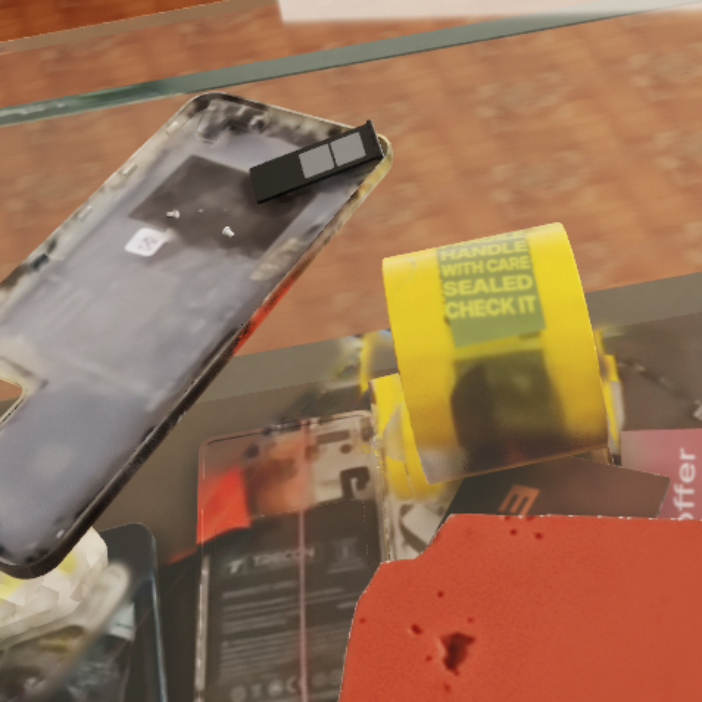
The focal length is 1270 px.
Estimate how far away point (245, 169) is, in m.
0.384
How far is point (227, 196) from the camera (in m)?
0.377
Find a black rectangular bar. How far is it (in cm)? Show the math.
Position in the image: (359, 147)
Edge pixels: (251, 184), (377, 138)
Apparent size = sqrt((377 - 251)**2 + (184 - 138)**2) = 134 px
Physical size ~ 4.0 cm
Distance from the camera = focal length * physical size / apparent size = 1270 * 4.0 / 134 = 37.9 cm
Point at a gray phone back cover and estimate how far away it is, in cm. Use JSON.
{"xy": [108, 386], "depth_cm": 33.0}
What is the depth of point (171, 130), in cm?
39.4
